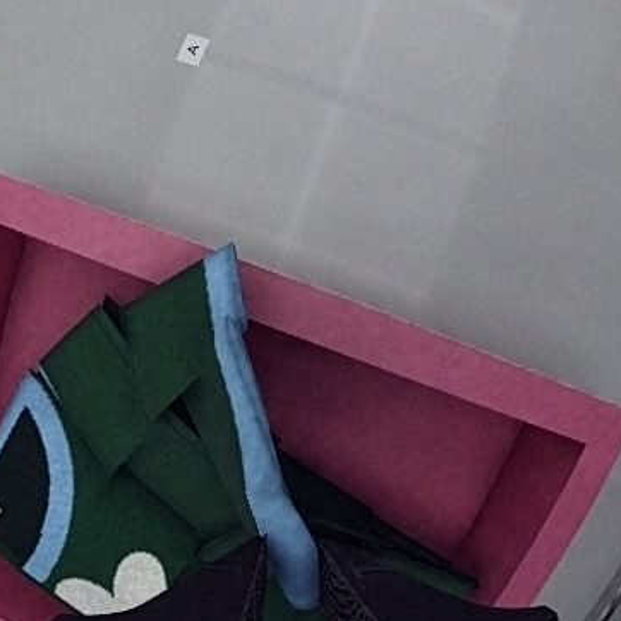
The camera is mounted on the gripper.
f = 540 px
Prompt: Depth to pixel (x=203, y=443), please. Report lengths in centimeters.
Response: 21.1 cm

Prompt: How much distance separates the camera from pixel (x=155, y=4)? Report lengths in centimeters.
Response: 27.8 cm

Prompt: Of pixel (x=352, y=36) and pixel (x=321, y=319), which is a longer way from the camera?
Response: Pixel (x=352, y=36)

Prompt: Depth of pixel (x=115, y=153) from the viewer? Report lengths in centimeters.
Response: 29.1 cm

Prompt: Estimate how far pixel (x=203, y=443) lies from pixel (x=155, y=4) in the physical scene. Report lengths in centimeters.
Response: 25.0 cm

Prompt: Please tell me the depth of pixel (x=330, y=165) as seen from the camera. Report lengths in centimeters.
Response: 29.1 cm

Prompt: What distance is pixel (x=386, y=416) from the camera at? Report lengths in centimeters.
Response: 30.6 cm

